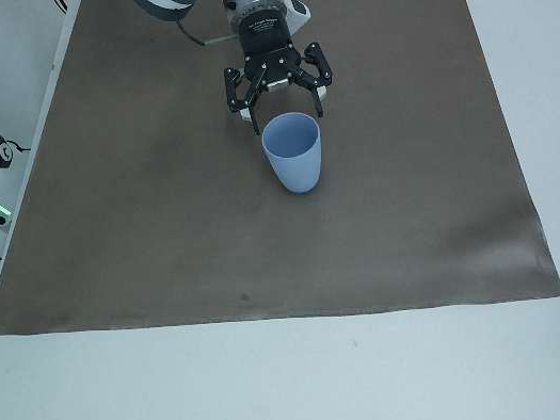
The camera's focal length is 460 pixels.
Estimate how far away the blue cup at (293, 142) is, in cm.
68.1
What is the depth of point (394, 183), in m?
0.674
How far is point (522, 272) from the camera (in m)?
0.574
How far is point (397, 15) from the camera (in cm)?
84.0
